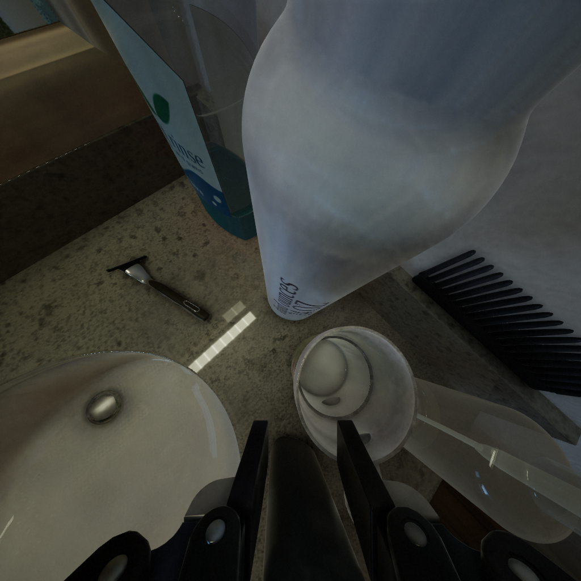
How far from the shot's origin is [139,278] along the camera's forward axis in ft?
0.75

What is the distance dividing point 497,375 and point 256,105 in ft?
0.91

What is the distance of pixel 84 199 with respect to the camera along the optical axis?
221 millimetres

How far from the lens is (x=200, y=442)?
0.30 meters

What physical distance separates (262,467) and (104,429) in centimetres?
43.9

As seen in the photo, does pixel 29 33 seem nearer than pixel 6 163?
Yes

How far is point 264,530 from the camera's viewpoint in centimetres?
18.7

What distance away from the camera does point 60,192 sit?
0.20 m

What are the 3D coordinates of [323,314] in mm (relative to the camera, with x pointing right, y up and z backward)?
(46, -34, -251)

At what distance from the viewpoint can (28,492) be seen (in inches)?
10.87

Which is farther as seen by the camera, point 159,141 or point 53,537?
point 53,537

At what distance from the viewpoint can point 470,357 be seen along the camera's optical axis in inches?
7.18

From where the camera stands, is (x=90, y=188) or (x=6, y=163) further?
(x=90, y=188)

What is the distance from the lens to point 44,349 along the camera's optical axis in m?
0.21

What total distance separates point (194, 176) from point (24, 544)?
0.56 metres

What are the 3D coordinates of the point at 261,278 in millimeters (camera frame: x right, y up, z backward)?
(-41, 17, -256)

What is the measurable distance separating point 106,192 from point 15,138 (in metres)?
0.07
